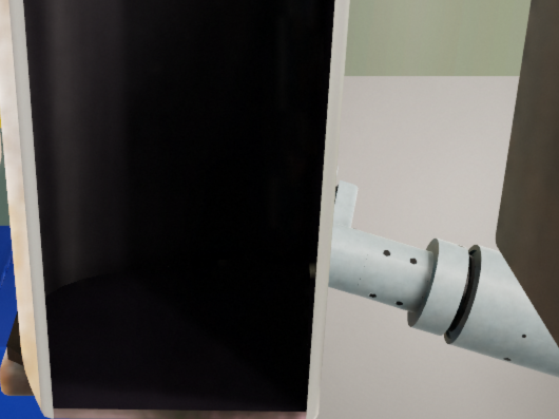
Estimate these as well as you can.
Q1. what depth is pixel [93, 12] at
A1. 107 millimetres

Q2. distance camera pixel [219, 329]
A2. 113 millimetres

Q3. Estimate how far pixel [484, 336] lies from pixel [470, 313] in the physical scene.
A3. 20 millimetres

Q4. distance camera pixel [33, 202]
A4. 86 millimetres

Q5. Estimate the camera's range to pixel [470, 313].
A5. 652 millimetres

Q6. For pixel [412, 308] and pixel [115, 71], whose distance to the camera is larger?
A6. pixel [412, 308]

Q7. What is the true 3D distance from pixel [219, 329] to pixel [93, 12]?
A7. 40 millimetres

